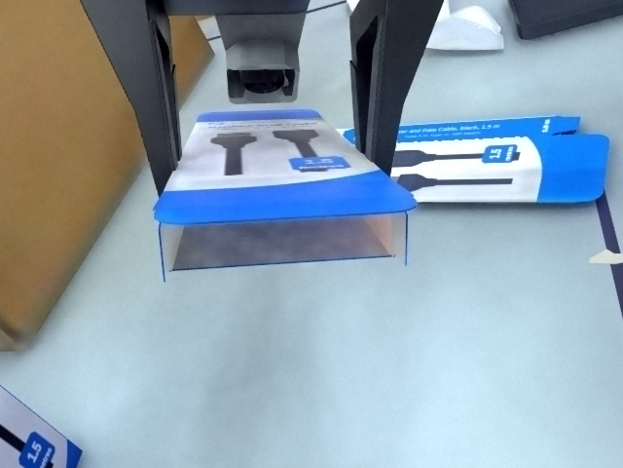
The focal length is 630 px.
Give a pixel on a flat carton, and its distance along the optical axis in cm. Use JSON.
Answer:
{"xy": [523, 142], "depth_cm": 40.7}

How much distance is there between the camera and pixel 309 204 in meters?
0.146

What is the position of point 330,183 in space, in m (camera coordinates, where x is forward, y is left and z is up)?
(0.171, -0.005, 0.014)

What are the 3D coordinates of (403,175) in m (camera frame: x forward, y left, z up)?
(0.427, -0.063, 0.039)

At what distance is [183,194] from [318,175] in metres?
0.040

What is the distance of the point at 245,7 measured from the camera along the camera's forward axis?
9.01 inches

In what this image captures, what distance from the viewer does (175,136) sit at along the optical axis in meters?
0.211

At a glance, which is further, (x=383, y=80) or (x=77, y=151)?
(x=77, y=151)

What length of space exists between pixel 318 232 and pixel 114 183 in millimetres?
383

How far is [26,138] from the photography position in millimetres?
467

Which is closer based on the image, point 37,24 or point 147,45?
point 147,45

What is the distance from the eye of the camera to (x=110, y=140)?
1.783ft

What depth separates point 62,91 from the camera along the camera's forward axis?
1.646 feet

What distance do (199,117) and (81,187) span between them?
22.8 centimetres

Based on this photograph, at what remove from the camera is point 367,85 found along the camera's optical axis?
0.223 metres

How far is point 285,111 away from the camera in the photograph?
336 mm

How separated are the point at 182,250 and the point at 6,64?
34.7 centimetres

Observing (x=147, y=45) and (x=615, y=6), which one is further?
(x=615, y=6)
